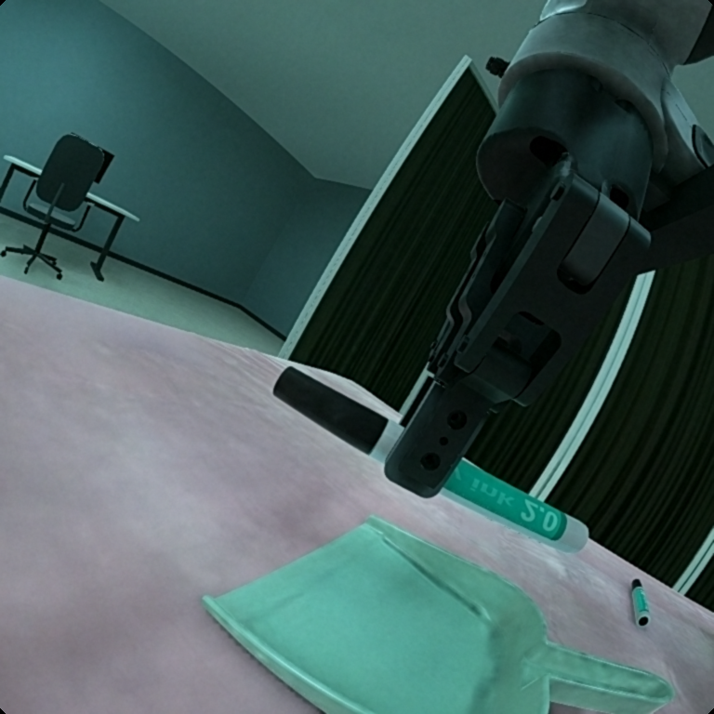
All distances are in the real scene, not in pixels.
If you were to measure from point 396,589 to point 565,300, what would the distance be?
0.540ft

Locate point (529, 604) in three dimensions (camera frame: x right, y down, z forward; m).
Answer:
(0.097, 0.139, 0.142)

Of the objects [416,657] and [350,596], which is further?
[350,596]

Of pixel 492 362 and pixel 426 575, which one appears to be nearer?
pixel 492 362

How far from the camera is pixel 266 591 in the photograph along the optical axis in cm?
11.5

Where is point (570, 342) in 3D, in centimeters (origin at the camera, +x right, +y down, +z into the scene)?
(5.3, -0.4, 7.4)

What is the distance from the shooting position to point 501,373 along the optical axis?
0.085 metres

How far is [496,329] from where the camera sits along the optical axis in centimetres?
8.0

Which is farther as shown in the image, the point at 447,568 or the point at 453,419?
the point at 447,568

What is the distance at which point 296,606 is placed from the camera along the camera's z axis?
115 millimetres

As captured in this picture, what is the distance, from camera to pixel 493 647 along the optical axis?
129 mm

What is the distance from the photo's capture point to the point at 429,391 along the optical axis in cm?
11.4

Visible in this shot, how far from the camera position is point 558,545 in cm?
11.6

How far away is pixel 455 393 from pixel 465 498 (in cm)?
4.6

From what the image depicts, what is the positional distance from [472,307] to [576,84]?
3.95 inches

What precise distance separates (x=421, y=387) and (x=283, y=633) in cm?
11.2

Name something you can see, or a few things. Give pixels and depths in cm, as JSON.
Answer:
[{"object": "marker pen", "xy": [498, 499], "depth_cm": 11.8}, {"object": "green dustpan", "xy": [351, 620], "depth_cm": 12.0}]

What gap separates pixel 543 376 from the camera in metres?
0.081
